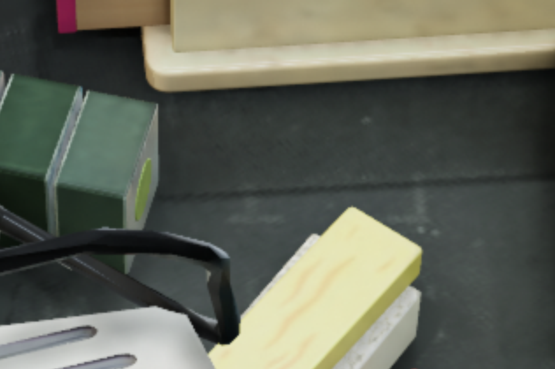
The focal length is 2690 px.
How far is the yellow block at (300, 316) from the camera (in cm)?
72.6
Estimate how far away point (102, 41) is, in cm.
83.0
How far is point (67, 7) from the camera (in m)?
0.807
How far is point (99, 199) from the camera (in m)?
0.747
